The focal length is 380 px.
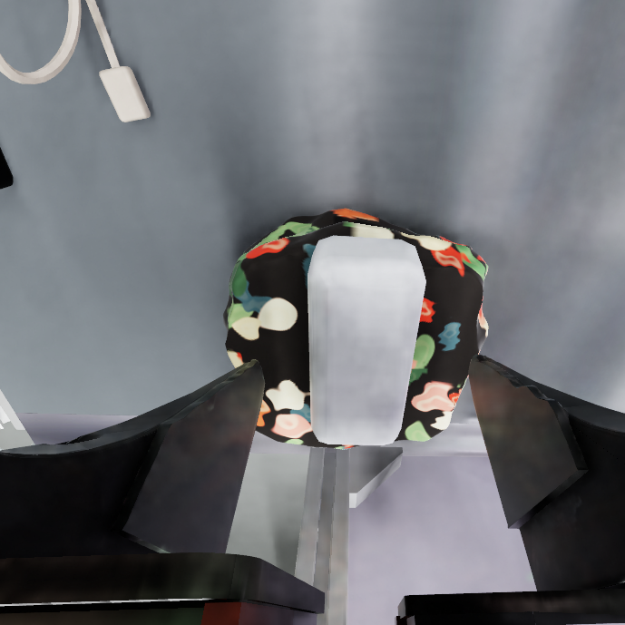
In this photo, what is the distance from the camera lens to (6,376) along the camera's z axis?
273 mm

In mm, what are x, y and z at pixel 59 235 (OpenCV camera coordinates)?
(-124, -38, 218)

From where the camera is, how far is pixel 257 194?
19.4 centimetres

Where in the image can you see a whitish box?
[343, 288]

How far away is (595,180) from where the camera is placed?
0.555 feet

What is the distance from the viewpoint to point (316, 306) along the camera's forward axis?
0.420 ft

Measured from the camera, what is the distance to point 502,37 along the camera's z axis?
150 millimetres

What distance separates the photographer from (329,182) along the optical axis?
187mm

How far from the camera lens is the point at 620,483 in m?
0.058

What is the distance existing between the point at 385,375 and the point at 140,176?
0.149 m

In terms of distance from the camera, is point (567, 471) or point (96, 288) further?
point (96, 288)

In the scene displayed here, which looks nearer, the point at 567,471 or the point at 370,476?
the point at 567,471

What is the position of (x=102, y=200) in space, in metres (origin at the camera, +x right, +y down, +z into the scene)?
(-0.097, -0.053, 0.205)

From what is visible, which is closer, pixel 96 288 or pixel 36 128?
pixel 36 128

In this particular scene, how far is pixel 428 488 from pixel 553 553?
0.194 meters

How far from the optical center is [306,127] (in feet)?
0.579

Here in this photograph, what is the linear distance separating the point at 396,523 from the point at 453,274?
0.610ft

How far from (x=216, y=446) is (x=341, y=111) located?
5.72 inches
